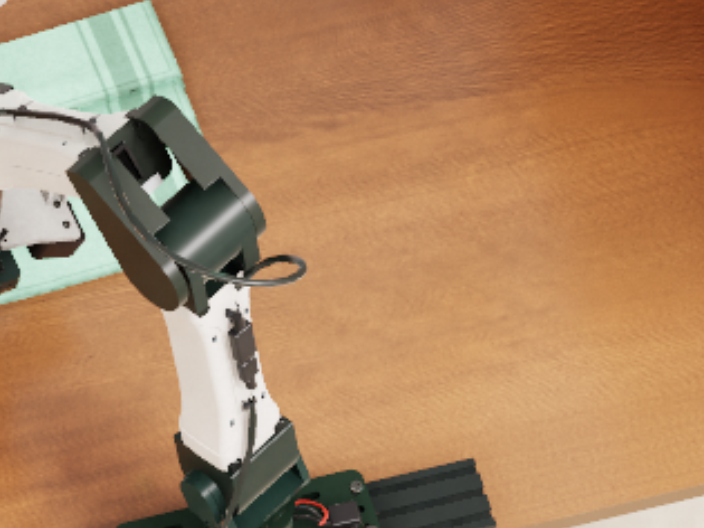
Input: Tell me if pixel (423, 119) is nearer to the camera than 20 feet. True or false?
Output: True.
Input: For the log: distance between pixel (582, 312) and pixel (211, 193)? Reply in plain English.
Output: Around 1.8 feet, point to point.
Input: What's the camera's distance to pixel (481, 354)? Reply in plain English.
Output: Somewhere near 14.4 feet.
